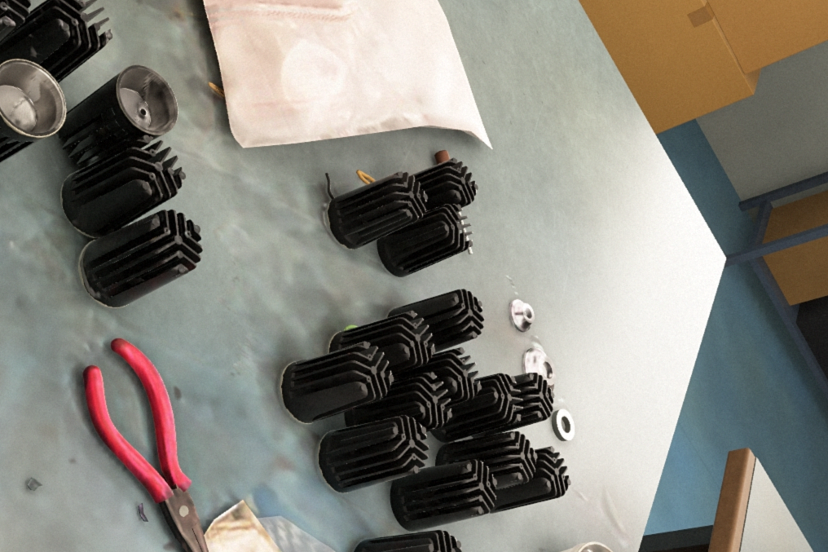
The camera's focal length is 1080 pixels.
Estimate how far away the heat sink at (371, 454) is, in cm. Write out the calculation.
Real size ≈ 8.5 cm
Edges: (318, 466), (425, 443)
Size in the image = sqrt((425 - 318)^2 + (466 - 443)^2) = 109 px
Depth = focal length * real size / size in the image = 1080 * 8.5 / 109 = 84.2 cm
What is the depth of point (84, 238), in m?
0.733
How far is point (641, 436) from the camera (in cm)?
123.0
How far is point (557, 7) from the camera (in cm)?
141.3
